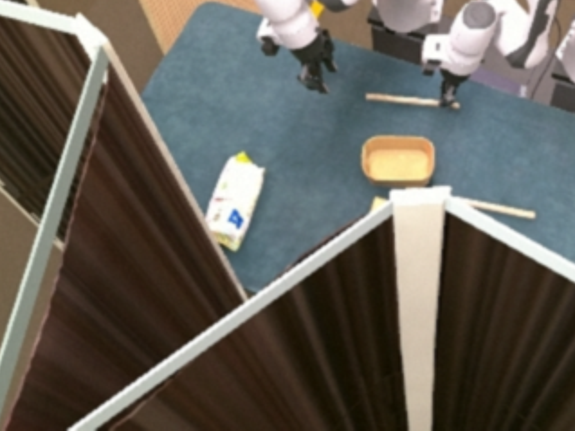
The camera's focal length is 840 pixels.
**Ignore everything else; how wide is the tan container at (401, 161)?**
roughly 0.17m

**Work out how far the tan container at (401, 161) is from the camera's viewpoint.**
roughly 2.02m

